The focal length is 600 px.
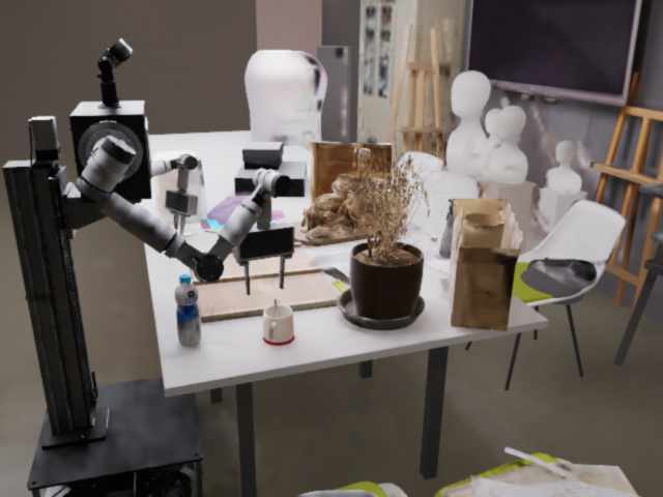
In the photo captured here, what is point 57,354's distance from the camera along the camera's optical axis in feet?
6.002

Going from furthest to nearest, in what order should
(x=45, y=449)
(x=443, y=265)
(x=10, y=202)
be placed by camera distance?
1. (x=443, y=265)
2. (x=45, y=449)
3. (x=10, y=202)

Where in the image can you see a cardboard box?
[491,287]

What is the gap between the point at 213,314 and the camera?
71.88 inches

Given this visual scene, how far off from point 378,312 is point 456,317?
9.24 inches

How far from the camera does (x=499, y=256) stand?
5.511ft

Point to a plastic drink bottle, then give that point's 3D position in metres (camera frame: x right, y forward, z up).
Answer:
[185,294], at (-0.392, 1.620, -0.124)

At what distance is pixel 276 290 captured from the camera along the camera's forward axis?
203.3cm

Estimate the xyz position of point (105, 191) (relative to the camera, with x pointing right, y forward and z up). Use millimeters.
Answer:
(-515, 1369, 131)

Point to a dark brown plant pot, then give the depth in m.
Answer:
(392, 266), 1.724 m

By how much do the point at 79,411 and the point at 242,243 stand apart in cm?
82.7

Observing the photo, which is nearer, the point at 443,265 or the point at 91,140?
the point at 91,140

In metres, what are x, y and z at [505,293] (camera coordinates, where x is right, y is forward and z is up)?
(0.505, 1.749, -0.131)

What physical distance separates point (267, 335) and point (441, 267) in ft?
2.697

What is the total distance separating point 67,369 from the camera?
1.823m

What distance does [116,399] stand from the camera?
213.5 centimetres

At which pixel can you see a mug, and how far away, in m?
(285, 329), 1.689 m

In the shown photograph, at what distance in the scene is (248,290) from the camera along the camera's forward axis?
1.636 meters

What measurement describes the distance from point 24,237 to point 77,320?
0.306 m

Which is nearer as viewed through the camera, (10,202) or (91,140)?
(91,140)

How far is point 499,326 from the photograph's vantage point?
178.8 cm
